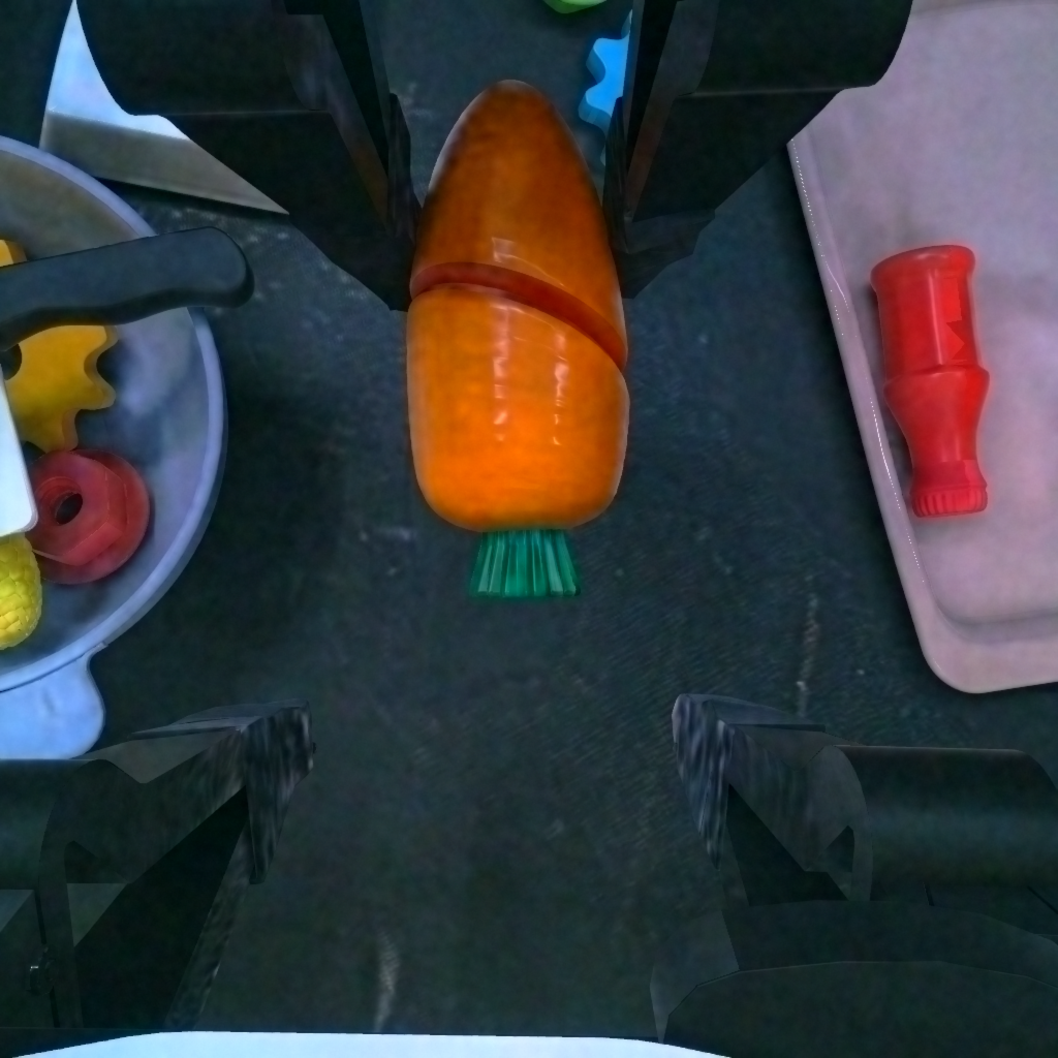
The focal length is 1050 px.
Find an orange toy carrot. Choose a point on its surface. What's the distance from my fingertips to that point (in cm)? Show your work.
Where the fingertips would meet: at (494, 721), depth ≈ 18.1 cm
Orange toy carrot: at (488, 353), depth ≈ 15.0 cm
Ahead = object depth - fingertip depth = 15.0 - 18.1 = -3.1 cm
Right of the fingertips ≈ 0.0 cm
Down from the fingertips ≈ -5.8 cm
Straight-line distance = √(ahead² + right² + down²) = √((-3.1)² + 0.0² + (-5.8)²) = 6.6 cm
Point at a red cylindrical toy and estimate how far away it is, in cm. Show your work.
Location: (947, 392)
Edge pixels: (920, 248), (951, 515)
Size in the image = √((951 - 920)² + (515 - 248)²) = 269 px
Real size ≈ 7.4 cm
Depth = focal length × real size / size in the image = 1050 × 7.4 / 269 = 28.9 cm
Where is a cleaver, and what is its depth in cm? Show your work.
Location: (185, 278)
Edge pixels: (114, 244), (129, 323)
Size in the image = √((129 - 114)² + (323 - 244)²) = 80 px
Real size ≈ 1.6 cm
Depth = focal length × real size / size in the image = 1050 × 1.6 / 80 = 21.0 cm
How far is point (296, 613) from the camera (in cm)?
27.5
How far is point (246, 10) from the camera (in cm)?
10.2
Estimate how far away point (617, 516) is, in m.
0.29
